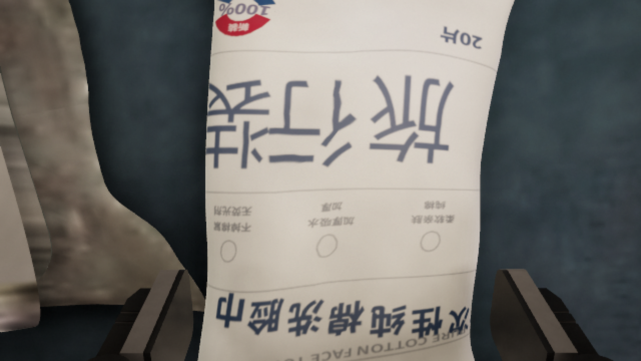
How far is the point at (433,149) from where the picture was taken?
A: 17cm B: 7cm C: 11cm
A
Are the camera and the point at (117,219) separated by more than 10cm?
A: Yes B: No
A
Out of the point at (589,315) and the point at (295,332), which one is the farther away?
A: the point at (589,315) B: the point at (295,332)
A
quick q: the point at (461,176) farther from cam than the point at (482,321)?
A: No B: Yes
A
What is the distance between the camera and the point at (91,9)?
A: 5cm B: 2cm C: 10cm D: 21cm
D
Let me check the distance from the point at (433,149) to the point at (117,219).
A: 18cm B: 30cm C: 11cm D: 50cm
C
